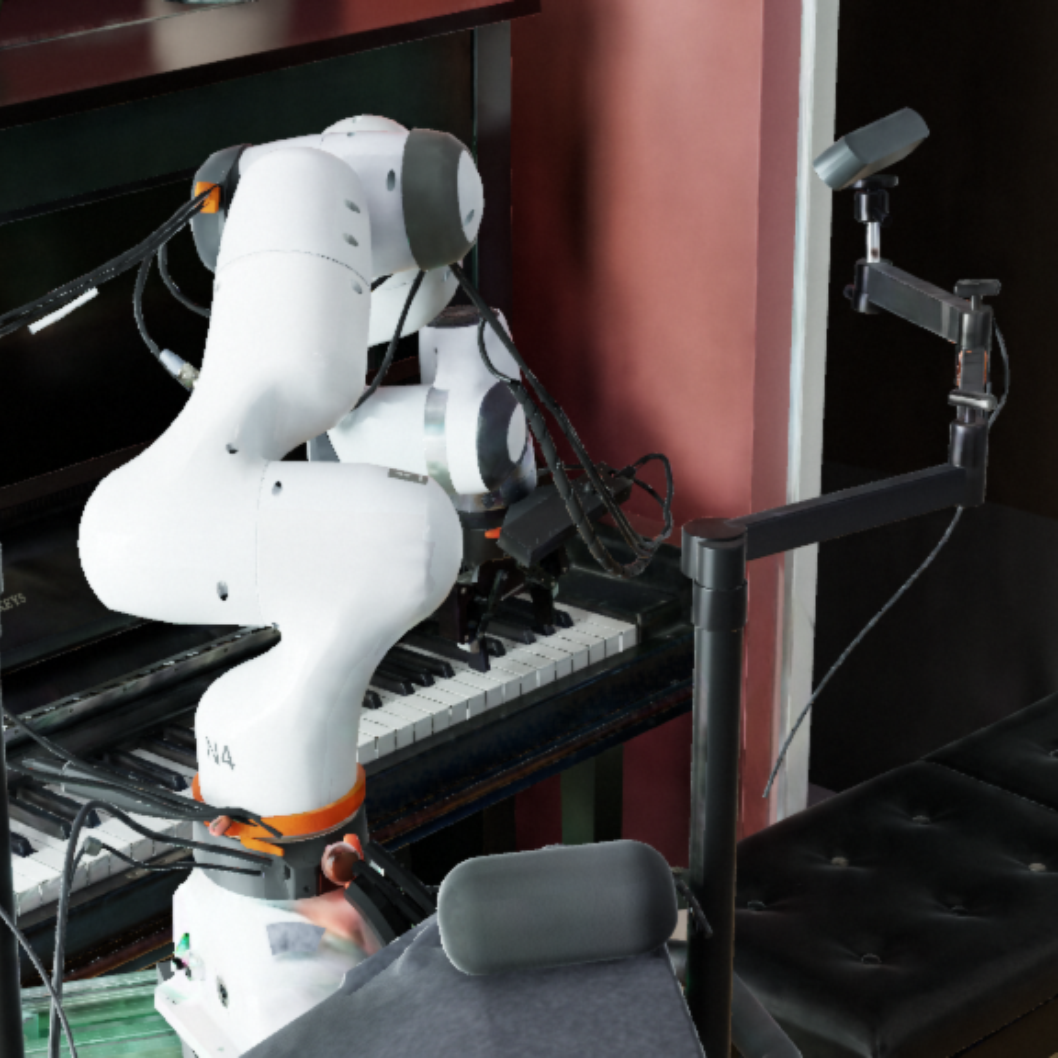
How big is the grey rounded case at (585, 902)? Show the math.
Actual size ≈ 14.5 cm
Edges: (437, 921), (675, 892)
Size in pixels = √((675 − 437)² + (921 − 892)²) = 240 px
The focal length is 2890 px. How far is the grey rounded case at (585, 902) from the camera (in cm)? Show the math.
Distance = focal length × actual size / size in pixels = 2890 × 14.5 / 240 = 174.6 cm
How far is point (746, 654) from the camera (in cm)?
309.2
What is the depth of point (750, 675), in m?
3.104
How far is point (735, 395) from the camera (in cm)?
300.3
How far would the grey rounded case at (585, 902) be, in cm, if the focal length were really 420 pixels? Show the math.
Distance = focal length × actual size / size in pixels = 420 × 14.5 / 240 = 25.4 cm
